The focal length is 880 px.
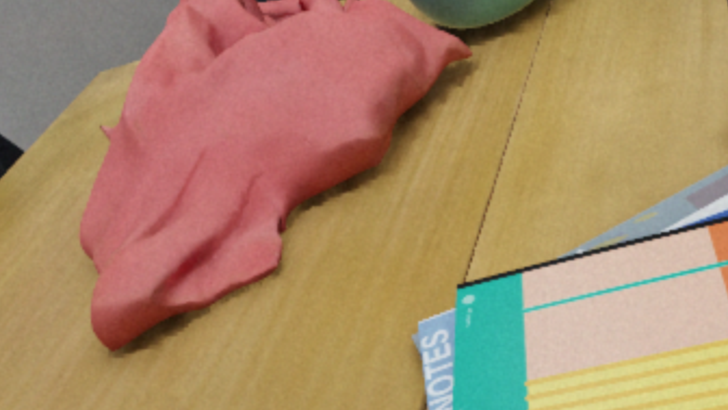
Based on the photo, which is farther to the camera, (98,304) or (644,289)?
(98,304)

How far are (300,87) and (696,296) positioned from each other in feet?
1.339

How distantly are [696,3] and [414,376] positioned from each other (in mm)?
429

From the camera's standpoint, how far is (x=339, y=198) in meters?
0.761

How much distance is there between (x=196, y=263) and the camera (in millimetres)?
735

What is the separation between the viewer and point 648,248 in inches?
20.30

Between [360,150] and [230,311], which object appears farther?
[360,150]

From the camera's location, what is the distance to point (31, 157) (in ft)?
3.940

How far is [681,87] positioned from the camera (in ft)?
2.188

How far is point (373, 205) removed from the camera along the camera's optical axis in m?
0.729

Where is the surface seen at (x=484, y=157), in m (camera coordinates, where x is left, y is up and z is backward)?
(-0.098, 0.039, -0.712)

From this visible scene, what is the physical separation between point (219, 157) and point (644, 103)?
14.28 inches

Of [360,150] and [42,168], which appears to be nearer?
[360,150]

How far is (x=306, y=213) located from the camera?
0.765 meters

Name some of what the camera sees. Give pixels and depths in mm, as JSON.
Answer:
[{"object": "salmon red sweatshirt", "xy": [219, 142], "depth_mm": 789}]

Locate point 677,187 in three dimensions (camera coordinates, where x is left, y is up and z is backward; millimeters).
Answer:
(-208, 12, -581)

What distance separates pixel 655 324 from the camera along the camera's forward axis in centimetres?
47.1

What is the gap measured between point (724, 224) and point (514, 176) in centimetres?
19.5
